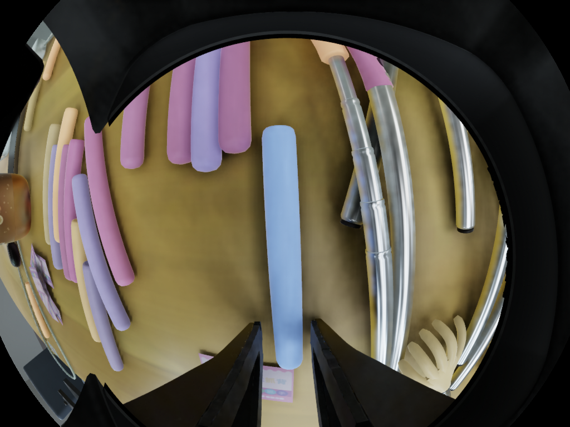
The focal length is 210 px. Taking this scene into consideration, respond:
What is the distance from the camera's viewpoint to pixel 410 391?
0.092ft

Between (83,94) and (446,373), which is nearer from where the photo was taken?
(83,94)

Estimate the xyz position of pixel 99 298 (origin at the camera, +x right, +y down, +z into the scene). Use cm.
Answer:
(-13.2, 6.1, 10.3)

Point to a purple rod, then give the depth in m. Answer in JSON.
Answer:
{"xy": [91, 235], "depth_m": 0.095}

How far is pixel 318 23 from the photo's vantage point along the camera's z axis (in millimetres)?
12

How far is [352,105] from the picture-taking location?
0.061 m

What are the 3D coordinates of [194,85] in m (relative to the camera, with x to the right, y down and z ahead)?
(-0.038, -0.054, 0.073)

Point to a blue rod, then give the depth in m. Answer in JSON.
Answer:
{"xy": [277, 167], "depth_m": 0.072}

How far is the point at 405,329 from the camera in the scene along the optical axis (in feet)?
0.238

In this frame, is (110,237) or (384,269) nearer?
(384,269)

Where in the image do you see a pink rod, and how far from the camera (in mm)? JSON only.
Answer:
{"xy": [93, 143], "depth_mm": 86}

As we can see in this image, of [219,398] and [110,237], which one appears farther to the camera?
[110,237]

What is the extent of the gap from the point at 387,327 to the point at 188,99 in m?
0.126

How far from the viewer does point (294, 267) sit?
7.7cm

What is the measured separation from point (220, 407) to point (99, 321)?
0.148 m

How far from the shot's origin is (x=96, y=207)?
0.283 ft

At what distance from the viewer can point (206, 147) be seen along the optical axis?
2.95 inches

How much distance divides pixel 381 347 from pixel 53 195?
23.3 centimetres

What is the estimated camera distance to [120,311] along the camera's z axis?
100 mm
